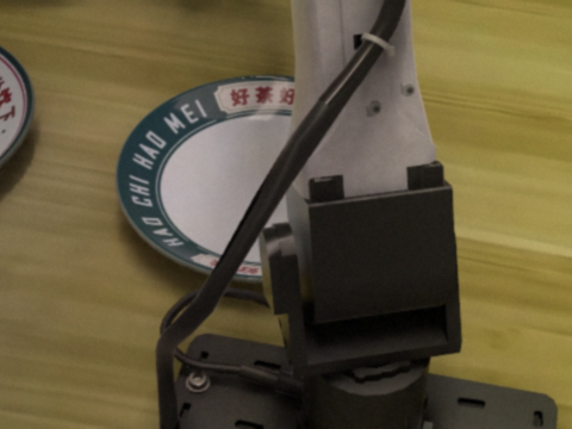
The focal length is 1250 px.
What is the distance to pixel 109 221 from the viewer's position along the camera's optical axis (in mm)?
773

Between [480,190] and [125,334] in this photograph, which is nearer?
[125,334]

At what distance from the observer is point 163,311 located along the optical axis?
0.72m

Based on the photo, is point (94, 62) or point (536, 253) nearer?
point (536, 253)

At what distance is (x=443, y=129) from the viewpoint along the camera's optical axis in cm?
83.8

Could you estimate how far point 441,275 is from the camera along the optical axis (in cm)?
56.7

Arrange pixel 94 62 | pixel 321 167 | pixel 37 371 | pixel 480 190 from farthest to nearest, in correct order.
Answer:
pixel 94 62
pixel 480 190
pixel 37 371
pixel 321 167

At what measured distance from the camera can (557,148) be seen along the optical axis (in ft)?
2.71

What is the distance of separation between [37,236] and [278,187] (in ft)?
0.96

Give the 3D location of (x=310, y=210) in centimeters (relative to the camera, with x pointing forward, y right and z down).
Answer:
(54.6, 1.1, -0.2)

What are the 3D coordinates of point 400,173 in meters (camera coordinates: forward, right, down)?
(0.553, 0.051, -0.018)

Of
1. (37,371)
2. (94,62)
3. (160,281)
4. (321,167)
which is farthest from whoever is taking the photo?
(94,62)

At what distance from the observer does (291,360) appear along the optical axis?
22.83 inches

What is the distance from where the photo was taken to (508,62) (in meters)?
0.89

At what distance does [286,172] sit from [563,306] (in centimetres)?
27.9

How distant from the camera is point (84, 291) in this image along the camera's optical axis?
28.83 inches

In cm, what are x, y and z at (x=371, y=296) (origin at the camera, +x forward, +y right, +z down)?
(56.6, 3.9, 3.7)

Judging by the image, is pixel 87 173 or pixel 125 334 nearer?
pixel 125 334

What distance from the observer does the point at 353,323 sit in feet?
1.96

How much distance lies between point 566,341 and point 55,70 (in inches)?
15.85

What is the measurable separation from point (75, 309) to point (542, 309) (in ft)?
0.89

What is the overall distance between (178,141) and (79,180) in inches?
2.66

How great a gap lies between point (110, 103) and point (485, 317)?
0.30 metres
